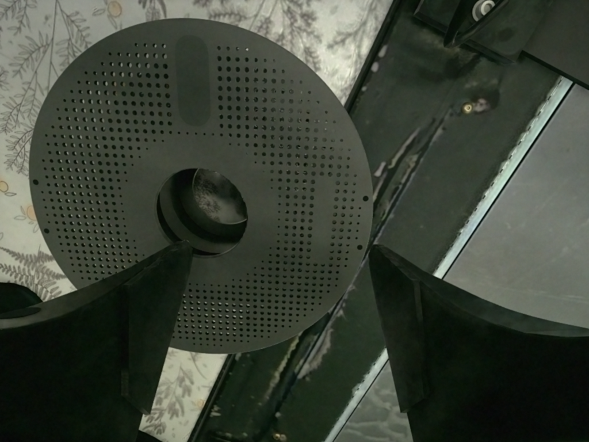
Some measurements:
In this image, the depth of the dark grey round spool at pixel (216, 84) is roughly 6.2 in.
From the surface at (578, 200) to the dark grey round spool at pixel (216, 84) it is 10.8 in.
From the camera's viewpoint, the farther of the surface at (256, 54) and the surface at (524, 15) is the surface at (524, 15).
Of the surface at (578, 200) and the surface at (141, 120), the one nearer the lens is the surface at (141, 120).
The surface at (447, 258) lies at roughly 10.0 in from the camera.
